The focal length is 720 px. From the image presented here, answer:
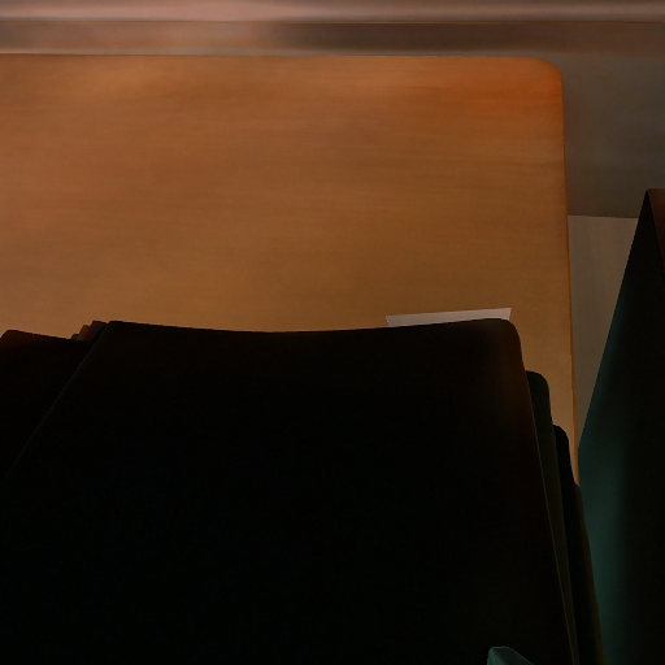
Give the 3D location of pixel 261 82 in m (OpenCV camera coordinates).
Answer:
(-0.058, -0.204, 0.586)

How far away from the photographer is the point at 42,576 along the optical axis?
17.9 cm

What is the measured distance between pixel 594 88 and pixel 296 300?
37.9 centimetres

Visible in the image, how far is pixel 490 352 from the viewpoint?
0.200m

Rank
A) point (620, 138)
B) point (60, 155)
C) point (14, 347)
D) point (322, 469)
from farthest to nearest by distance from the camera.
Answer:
point (620, 138) → point (60, 155) → point (14, 347) → point (322, 469)

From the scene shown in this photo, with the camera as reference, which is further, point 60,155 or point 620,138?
point 620,138

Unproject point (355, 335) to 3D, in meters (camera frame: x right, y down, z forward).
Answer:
(0.007, 0.001, 0.221)

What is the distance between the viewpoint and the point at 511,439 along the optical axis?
0.588 feet

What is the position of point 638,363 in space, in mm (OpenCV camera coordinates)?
(261, 26, 611)

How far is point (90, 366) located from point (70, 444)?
31mm

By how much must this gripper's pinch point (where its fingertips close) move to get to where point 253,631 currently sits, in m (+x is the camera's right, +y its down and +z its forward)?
(-0.006, 0.014, 0.058)

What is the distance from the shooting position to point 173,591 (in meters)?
0.174

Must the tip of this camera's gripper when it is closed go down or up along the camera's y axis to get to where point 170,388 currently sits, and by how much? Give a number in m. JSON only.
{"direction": "up", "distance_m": 0.037}

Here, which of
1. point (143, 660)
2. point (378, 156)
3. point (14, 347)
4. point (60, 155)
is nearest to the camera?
point (143, 660)

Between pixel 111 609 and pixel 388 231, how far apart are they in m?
0.295

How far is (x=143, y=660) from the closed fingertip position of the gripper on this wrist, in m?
0.069

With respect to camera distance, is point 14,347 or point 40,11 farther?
point 40,11

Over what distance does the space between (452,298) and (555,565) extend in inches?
9.09

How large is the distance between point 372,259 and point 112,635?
274 mm

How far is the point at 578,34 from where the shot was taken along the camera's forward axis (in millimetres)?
581

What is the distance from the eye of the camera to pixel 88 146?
1.738 ft

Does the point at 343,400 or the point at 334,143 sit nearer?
the point at 343,400

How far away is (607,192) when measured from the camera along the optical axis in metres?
0.673

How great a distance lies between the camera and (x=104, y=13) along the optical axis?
2.131 feet

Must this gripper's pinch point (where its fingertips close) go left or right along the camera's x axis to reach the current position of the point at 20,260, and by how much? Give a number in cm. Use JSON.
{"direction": "left", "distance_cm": 17.6}

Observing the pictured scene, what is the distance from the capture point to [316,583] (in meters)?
0.168

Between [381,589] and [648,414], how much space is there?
1.518 feet
